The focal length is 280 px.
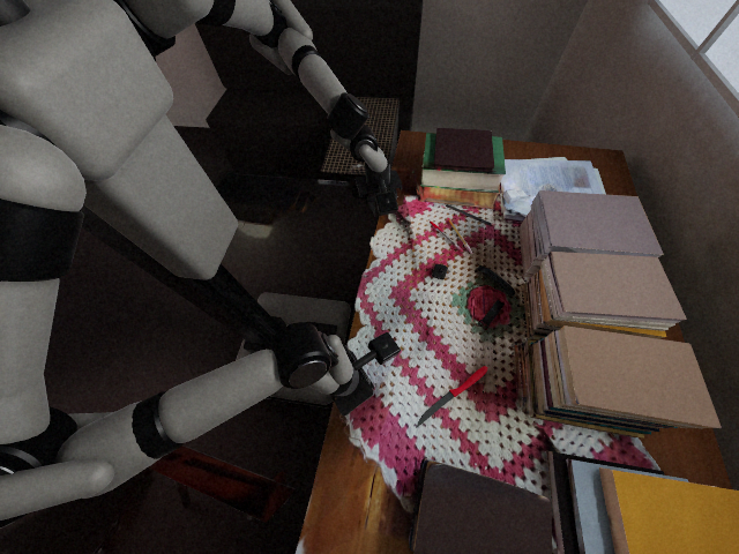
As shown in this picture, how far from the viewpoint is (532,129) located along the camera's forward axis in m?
1.973

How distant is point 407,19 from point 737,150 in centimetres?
147.1

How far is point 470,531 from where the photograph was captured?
0.473m

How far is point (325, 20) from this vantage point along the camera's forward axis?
60.18 inches

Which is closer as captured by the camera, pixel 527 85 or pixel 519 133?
pixel 527 85

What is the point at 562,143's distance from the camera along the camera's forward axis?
61.24 inches

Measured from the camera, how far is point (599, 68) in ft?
4.273

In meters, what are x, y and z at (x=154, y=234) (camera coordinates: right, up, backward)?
(-0.349, 0.068, -0.460)

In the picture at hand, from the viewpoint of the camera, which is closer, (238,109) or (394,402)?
(394,402)

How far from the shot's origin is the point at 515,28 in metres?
1.597

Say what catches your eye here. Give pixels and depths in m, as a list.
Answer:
- crocheted tablecloth (387,426): 0.611 m
- paperback (648,381): 0.475 m
- pale blue book (581,485): 0.516 m

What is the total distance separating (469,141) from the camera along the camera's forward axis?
83.1cm

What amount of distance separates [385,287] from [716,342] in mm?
846

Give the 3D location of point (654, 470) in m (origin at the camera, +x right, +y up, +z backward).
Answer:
(0.539, -0.367, -0.537)

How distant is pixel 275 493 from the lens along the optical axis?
642 mm

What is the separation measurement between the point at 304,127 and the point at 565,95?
1504 mm

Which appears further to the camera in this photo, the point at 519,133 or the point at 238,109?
the point at 519,133

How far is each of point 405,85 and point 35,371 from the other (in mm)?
2034
